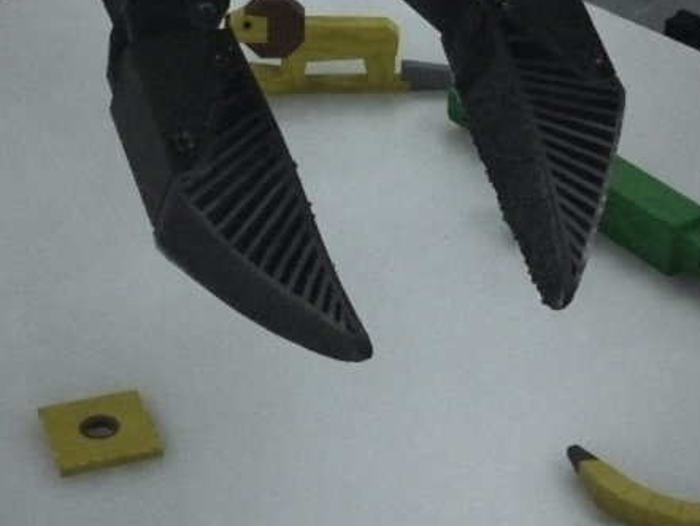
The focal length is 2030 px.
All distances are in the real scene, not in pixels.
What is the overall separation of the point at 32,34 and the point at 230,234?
0.350 metres

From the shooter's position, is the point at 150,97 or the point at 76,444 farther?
the point at 76,444

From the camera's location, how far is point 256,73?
714 mm

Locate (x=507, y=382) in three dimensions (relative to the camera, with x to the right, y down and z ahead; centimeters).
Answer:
(4.4, 3.4, 57.1)

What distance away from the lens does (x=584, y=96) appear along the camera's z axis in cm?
45.3

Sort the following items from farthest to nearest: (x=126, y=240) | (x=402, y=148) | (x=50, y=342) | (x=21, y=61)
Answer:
(x=21, y=61)
(x=402, y=148)
(x=126, y=240)
(x=50, y=342)

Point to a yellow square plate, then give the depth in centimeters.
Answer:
(111, 452), 53.6 centimeters

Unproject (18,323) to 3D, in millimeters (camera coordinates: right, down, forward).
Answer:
(-97, 18, 594)

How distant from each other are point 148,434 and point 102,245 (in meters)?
0.105

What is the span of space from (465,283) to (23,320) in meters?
0.133

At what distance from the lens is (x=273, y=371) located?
22.62 inches

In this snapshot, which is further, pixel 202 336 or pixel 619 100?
pixel 202 336

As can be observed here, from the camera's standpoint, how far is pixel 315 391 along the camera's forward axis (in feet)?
1.858

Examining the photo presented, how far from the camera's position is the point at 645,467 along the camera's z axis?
0.539 meters

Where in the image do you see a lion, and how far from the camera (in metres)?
(294, 37), 0.704 metres

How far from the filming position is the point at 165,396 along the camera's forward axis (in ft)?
1.849

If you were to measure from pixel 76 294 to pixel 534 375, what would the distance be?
0.140m

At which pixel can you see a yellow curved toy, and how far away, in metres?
[596, 472], 0.524 metres

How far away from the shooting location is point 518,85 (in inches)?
17.67

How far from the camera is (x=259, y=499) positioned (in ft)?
1.725
